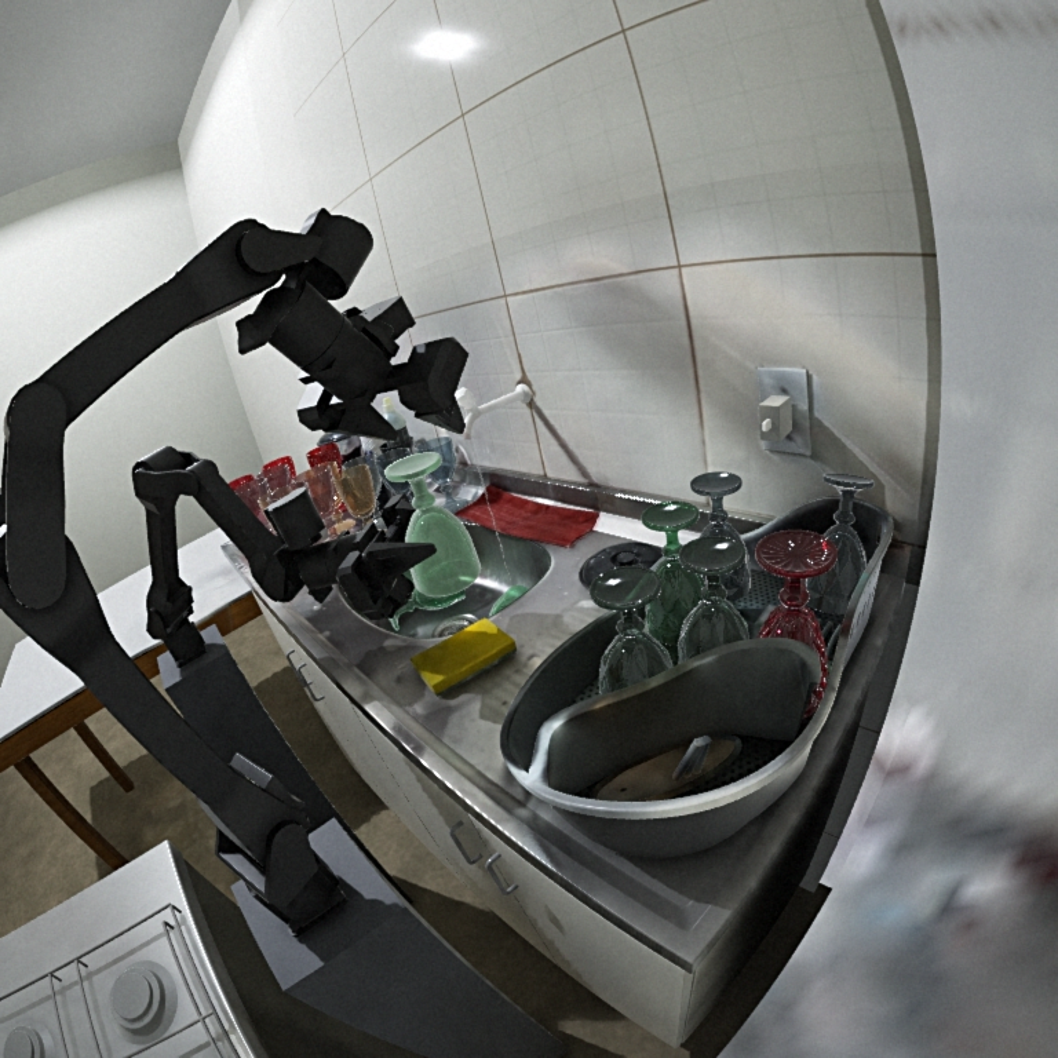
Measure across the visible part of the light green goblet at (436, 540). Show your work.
Actual span ≈ 16.6 cm
Edges: (408, 456), (454, 593)
Span in the image = √((454 − 408)² + (593 − 456)²) = 145 px
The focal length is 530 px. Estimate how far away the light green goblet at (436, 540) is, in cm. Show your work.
Depth = focal length × actual span ÷ span in the image = 530 × 16.6 ÷ 145 = 60.7 cm
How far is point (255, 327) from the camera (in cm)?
32.7
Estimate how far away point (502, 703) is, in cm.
57.9
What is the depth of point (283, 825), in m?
0.32
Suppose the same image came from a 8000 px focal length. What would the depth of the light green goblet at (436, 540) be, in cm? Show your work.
Depth = focal length × actual span ÷ span in the image = 8000 × 16.6 ÷ 145 = 915.9 cm
